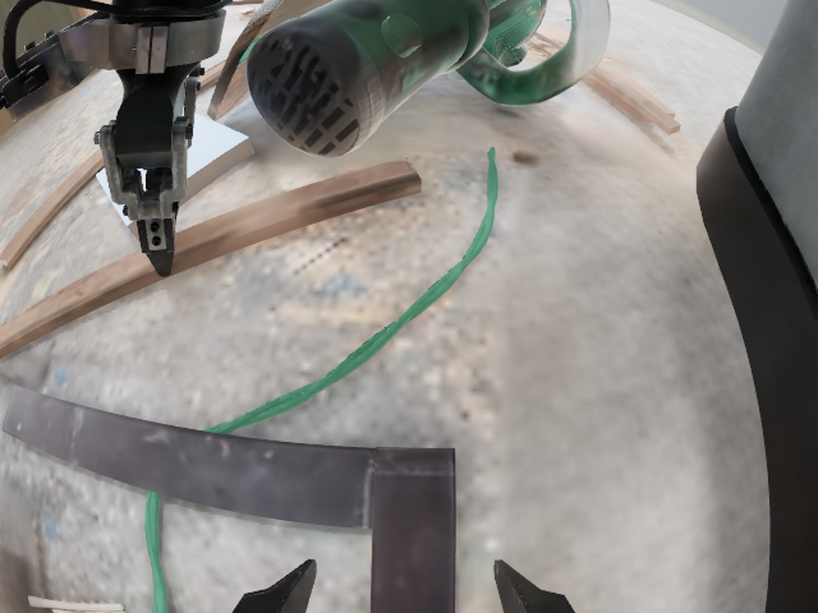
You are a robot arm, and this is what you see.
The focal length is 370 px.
[request] How much does the wrist need to advance for the fingertips to be even with pixel [701, 162]? Tell me briefly.
[reply] 48 mm more.
[request] How far forward until the jaws are level with the green cord seen at [417, 307]? Tell me briefly.
[reply] 77 mm or so.
[request] side-to-side offset of the dark grey try square seen at [375, 491] from fingertips
Answer in a sentence.
[reply] It comes to 13 mm to the left.
[request] how far pixel [21, 230] from gripper fingers
Answer in a sentence.
[reply] The fingertips are 447 mm from pixel [21, 230].
[request] How much does the wrist need to advance for the fingertips to be even with the dark grey try square seen at [375, 491]? Answer in a sentence.
[reply] It's 31 mm.
[request] Say whether the arm needs to shift left or right to align with pixel [701, 162]. Answer in a sentence.
[reply] I'd say right.
[request] How far forward is the thin brown batten seen at [102, 285], measured from the fingertips along where the gripper points? Tell me briefly.
[reply] 75 mm in the pointing direction.
